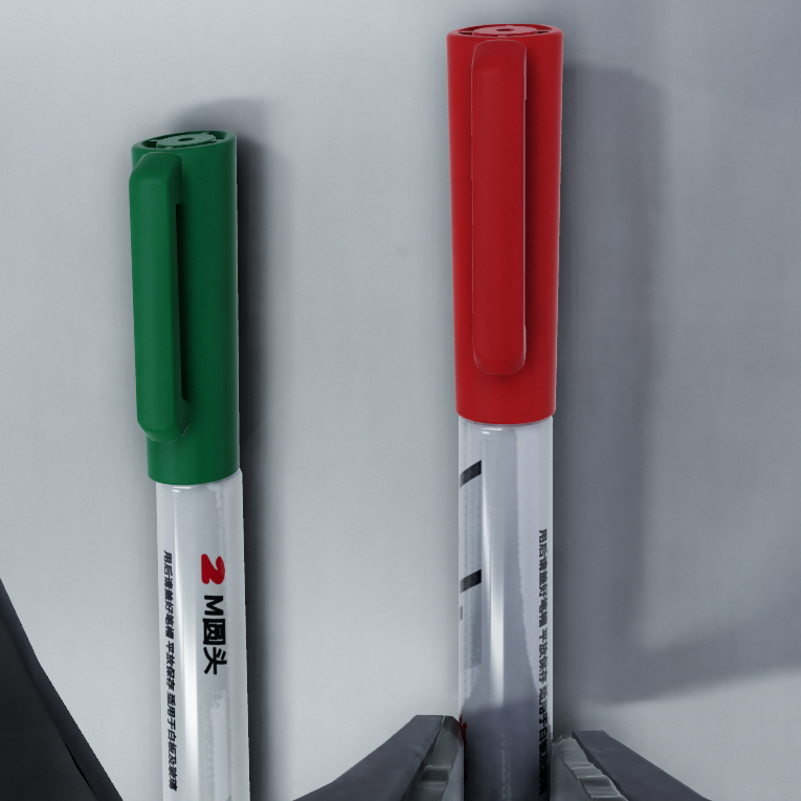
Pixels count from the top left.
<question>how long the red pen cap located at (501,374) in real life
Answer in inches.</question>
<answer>1.6 inches.</answer>
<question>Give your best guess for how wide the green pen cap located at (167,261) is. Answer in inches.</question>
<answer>0.5 inches.</answer>
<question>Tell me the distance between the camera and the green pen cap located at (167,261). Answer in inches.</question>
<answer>4.5 inches.</answer>
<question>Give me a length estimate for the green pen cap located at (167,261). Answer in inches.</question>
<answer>1.6 inches.</answer>
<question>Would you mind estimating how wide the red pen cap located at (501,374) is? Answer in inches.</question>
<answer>0.4 inches.</answer>
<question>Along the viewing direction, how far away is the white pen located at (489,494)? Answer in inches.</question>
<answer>4.2 inches.</answer>
